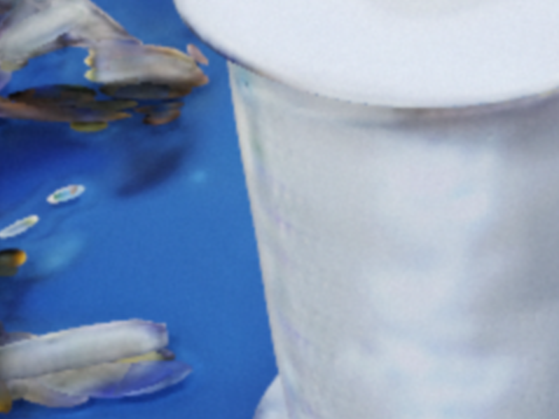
Prompt: Estimate the distance from the camera to the point at (x=459, y=111). Answer in millimetres. Digits only.
Response: 468

Prompt: Is the white ribbon spool near (x=396, y=134) more than 1000 millimetres from where the picture was taken?
Response: Nope.

Prompt: What depth does the camera see the point at (x=316, y=268) at in millimetres? Digits only.
Response: 502

Prompt: Could you estimate how far the point at (x=541, y=136) is from the camera in millimetres? Digits only.
Response: 476

Prompt: How far back from the lens is the point at (x=33, y=17) in millimetres? Digits only.
Response: 703

